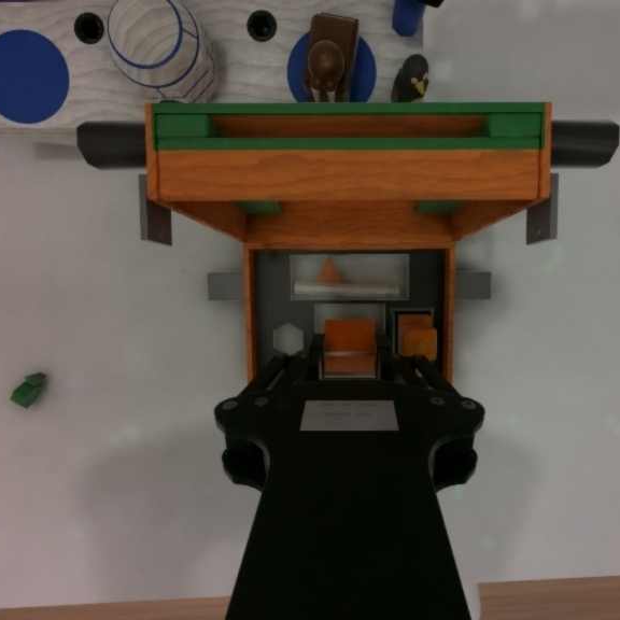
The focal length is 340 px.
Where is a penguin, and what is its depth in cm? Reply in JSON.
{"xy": [413, 73], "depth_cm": 13.4}
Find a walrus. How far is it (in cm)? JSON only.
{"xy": [324, 76], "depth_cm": 13.6}
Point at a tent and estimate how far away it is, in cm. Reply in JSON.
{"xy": [342, 343], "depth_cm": 17.6}
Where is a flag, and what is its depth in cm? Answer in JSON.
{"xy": [324, 287], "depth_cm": 19.7}
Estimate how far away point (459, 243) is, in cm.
20.7
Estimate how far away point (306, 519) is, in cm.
7.5
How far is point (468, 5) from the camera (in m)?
0.195
